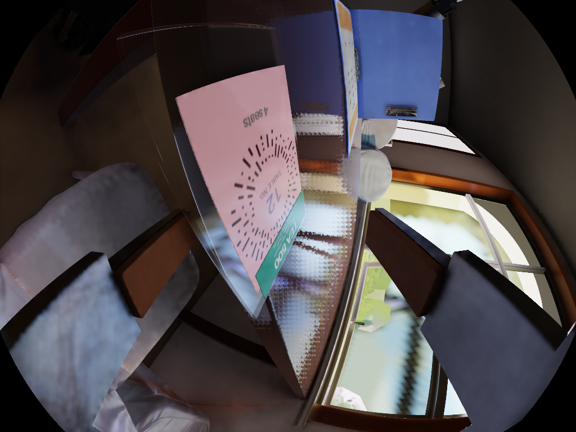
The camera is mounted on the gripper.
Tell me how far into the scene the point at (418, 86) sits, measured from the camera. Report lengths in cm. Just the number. 44.5
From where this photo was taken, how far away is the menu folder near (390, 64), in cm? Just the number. 42.0
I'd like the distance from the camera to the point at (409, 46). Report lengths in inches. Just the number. 14.5
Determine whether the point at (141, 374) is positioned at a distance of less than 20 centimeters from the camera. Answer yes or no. no
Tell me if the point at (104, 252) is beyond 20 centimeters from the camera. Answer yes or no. yes
